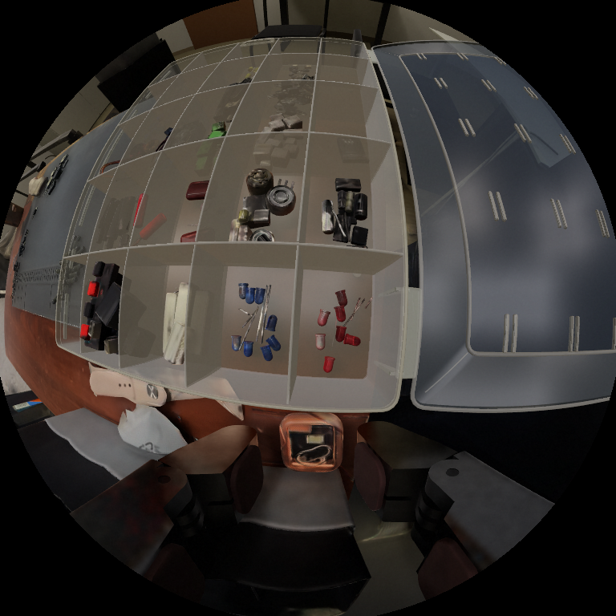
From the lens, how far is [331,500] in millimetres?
88

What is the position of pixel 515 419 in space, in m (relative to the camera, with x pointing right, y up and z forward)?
(0.479, -0.259, 0.288)

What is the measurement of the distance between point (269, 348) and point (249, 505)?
0.082 metres

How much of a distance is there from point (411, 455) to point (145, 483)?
0.321 ft

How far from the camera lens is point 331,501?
0.285 feet

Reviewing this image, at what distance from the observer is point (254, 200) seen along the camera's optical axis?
0.113 meters

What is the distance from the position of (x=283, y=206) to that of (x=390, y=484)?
0.137m

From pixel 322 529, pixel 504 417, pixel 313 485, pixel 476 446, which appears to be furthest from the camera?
pixel 476 446

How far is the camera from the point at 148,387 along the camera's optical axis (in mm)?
115

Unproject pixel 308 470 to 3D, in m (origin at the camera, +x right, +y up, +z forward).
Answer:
(0.000, -0.102, 0.110)

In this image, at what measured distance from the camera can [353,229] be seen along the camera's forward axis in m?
0.119

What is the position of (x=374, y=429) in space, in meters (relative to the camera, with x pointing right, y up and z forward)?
(0.034, -0.062, 0.095)

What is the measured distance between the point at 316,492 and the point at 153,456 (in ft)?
0.375

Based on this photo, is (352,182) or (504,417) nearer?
(352,182)

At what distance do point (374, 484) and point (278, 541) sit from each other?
53mm

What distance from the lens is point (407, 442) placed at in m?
0.077

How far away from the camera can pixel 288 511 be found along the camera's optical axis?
3.09 inches

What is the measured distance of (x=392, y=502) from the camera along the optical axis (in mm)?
57

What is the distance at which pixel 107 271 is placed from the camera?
0.094m

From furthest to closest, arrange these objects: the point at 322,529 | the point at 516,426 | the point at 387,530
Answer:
the point at 516,426, the point at 387,530, the point at 322,529

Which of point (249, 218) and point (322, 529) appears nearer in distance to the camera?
point (322, 529)

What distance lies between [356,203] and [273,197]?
0.049m

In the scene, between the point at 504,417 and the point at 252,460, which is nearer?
the point at 252,460
